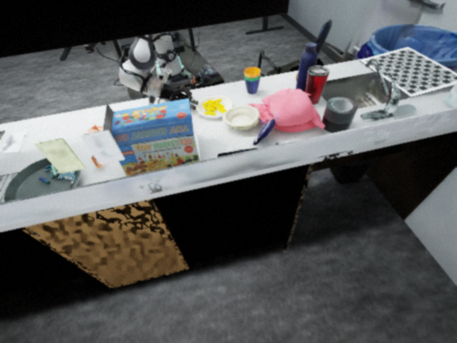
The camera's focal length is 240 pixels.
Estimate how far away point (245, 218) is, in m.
1.191
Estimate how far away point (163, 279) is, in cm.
151.4
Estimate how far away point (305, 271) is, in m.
1.485
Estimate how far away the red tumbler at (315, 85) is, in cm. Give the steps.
Actual span ~ 13.2 cm
Edge pixels: (314, 104), (317, 76)
Apparent span = sqrt((317 - 314)**2 + (104 - 76)**2) = 28 px
Depth = focal length * actual span / apparent span = 240 * 13.2 / 28 = 113.1 cm
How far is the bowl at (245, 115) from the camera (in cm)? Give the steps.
Actual span ~ 15.8 cm
Edge pixels: (222, 116), (258, 116)
Apparent span = 258 - 222 = 36 px
Depth = focal length * actual span / apparent span = 240 * 15.8 / 36 = 105.3 cm
